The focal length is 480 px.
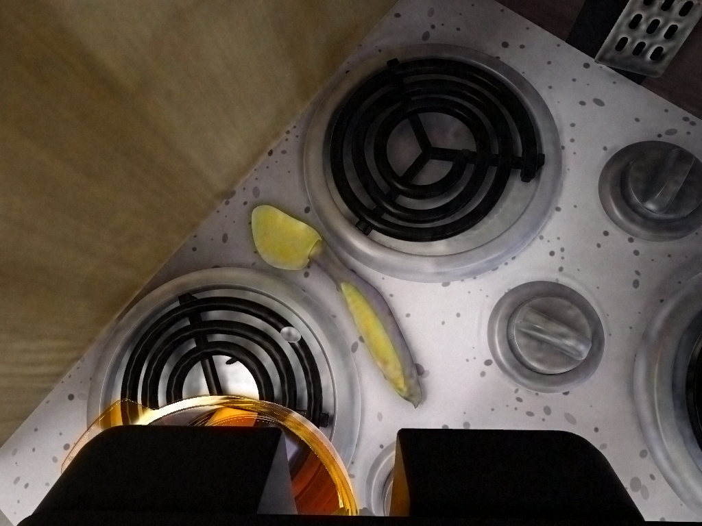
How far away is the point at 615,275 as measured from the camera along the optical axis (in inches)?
9.39

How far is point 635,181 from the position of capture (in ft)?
0.777

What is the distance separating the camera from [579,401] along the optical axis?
0.226 metres

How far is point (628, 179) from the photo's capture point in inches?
9.35

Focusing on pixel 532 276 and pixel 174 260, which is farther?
pixel 174 260

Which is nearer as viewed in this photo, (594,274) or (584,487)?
(584,487)

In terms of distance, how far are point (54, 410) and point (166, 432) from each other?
9.84 inches

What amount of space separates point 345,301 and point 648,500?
163 millimetres

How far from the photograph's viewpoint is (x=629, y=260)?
9.43 inches

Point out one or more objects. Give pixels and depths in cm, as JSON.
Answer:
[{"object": "yellow utensil", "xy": [374, 316], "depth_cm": 23.7}, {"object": "stove knob", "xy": [648, 189], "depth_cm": 23.5}, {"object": "silver hanging utensil", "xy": [613, 57], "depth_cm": 22.5}]

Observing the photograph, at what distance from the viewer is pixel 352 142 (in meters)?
0.250

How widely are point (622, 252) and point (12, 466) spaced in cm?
32.6

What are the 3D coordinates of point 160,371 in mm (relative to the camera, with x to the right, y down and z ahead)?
(-92, 53, 234)

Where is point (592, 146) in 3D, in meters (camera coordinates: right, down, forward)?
(0.128, -0.062, 0.255)

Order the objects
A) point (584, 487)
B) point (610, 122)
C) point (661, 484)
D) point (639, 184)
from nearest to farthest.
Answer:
point (584, 487)
point (661, 484)
point (639, 184)
point (610, 122)

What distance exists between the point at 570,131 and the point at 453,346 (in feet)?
0.433

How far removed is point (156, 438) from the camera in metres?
0.047

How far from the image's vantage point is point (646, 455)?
218 millimetres
